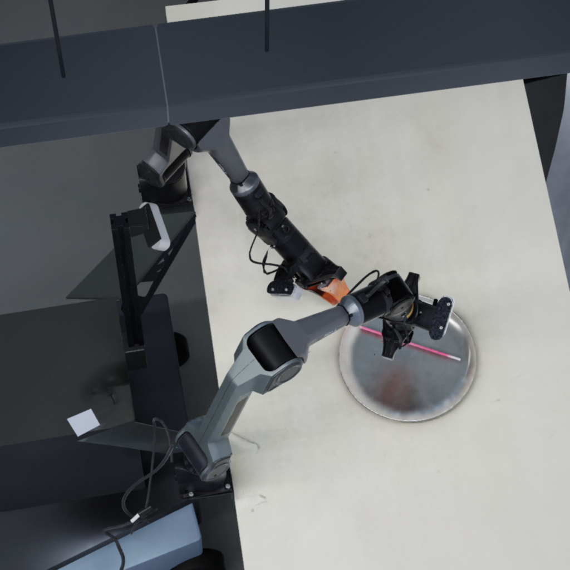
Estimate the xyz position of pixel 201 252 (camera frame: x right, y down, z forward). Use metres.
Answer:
(-0.162, -0.062, 3.939)

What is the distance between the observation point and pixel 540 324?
3.886m

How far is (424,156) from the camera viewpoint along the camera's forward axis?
13.226 feet

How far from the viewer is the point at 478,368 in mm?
3847

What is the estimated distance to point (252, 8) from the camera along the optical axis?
13.673ft

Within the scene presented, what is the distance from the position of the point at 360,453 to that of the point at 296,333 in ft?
1.446

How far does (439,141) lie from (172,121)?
2.210 metres

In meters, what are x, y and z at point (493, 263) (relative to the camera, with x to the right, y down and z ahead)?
(0.403, -0.041, 3.937)

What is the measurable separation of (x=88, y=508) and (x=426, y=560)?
852 millimetres

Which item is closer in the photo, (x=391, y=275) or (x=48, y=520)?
(x=391, y=275)

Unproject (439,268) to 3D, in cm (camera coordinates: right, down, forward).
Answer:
(29.8, -3.2, 393.1)

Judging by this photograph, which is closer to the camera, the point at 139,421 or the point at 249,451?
the point at 249,451

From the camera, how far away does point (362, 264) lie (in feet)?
12.903

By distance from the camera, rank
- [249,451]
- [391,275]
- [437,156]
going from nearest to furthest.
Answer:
[391,275], [249,451], [437,156]

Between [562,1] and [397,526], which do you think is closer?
[562,1]

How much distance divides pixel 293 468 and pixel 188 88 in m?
1.974

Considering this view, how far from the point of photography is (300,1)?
4176 millimetres

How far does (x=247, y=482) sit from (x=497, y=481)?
0.461 meters

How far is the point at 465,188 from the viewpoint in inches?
157.62

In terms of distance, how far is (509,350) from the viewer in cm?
386.2

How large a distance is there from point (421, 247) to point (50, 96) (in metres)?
2.152

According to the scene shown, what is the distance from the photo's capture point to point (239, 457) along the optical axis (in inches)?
148.35

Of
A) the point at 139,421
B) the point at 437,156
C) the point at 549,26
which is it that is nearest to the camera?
the point at 549,26
